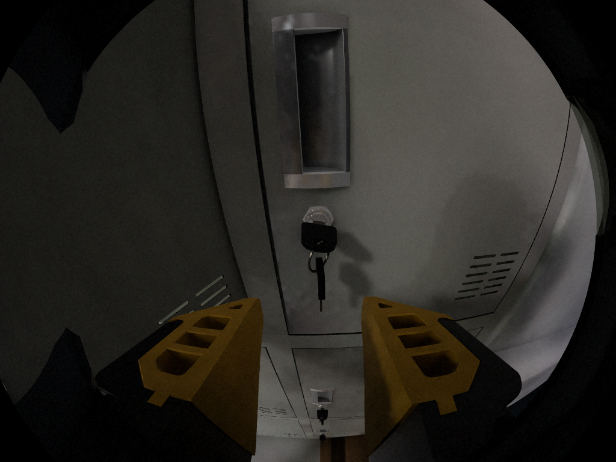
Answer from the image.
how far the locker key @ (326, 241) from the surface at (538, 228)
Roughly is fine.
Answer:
22 centimetres
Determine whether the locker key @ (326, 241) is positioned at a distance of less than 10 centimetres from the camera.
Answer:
no
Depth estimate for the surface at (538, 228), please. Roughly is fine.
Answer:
16 centimetres
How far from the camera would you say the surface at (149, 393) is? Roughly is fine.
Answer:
3 centimetres
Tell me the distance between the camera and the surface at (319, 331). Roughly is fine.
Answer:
23 centimetres
